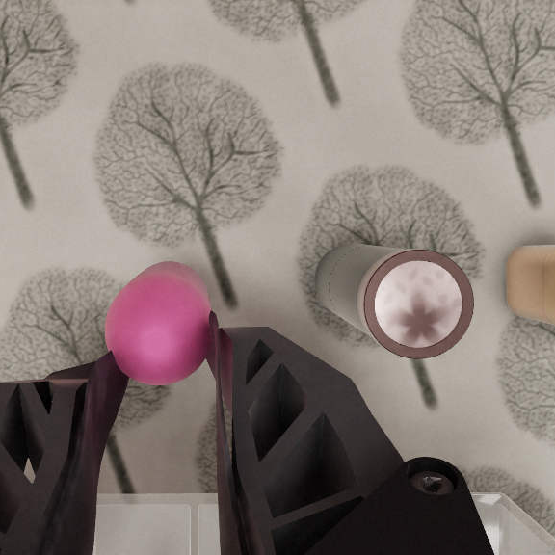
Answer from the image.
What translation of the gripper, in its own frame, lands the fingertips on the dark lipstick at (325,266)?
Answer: In the end effector's own frame, reaching the dark lipstick at (325,266) takes a move of 4.0 cm to the right, 2.4 cm down and 6.6 cm forward.
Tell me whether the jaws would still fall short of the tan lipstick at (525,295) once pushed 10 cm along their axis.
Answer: No
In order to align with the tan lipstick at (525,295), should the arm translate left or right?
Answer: With the gripper as reference, the tan lipstick at (525,295) sits to the right.
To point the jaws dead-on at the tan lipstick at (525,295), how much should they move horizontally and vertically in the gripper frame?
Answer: The sideways and vertical offset from the gripper's axis to the tan lipstick at (525,295) is 9.2 cm to the right and 3.0 cm down.
